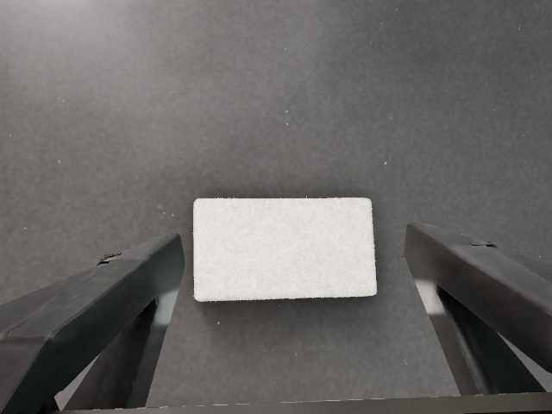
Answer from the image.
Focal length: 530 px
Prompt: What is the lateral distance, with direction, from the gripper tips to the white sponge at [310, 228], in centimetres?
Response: 1.6 cm to the right

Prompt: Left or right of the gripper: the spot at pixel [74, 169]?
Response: Left

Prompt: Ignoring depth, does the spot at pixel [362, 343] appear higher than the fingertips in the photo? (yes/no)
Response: No

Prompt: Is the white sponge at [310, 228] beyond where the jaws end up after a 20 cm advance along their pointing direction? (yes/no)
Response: No

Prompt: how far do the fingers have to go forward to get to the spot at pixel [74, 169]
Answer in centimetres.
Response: 15.4 cm

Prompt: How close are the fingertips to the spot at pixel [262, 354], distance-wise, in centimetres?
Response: 18.3 cm

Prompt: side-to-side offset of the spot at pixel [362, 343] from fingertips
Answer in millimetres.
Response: 50 mm to the right

